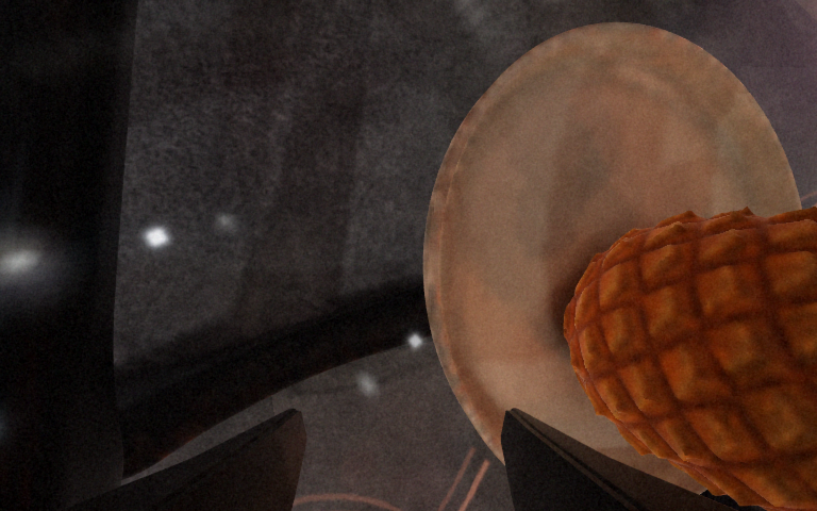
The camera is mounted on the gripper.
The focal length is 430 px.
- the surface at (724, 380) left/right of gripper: right
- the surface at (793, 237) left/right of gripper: right
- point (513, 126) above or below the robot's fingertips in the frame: above
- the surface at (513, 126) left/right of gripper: right
